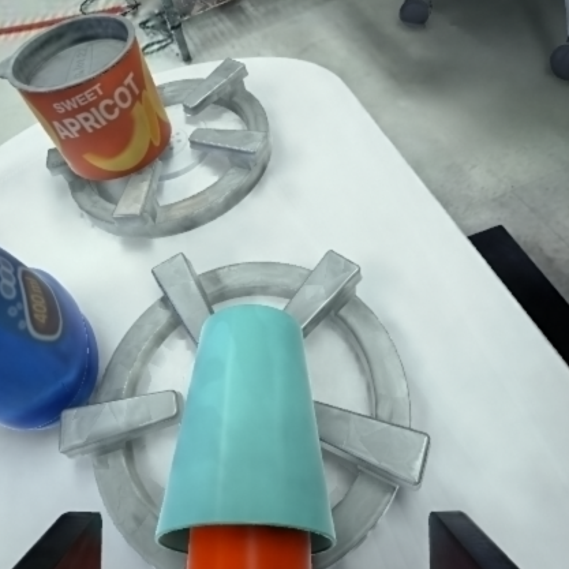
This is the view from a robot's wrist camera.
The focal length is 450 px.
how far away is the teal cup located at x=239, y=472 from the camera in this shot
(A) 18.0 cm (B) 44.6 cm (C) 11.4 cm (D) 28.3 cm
C
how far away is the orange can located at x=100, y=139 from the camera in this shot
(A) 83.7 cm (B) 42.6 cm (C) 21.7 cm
C
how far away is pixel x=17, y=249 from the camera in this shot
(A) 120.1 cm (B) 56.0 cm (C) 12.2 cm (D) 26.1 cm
D
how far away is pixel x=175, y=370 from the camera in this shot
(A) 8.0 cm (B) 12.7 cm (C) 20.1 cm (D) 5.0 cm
C
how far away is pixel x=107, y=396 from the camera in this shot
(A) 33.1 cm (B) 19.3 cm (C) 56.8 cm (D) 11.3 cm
B
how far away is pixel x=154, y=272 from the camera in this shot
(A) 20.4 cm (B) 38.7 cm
A
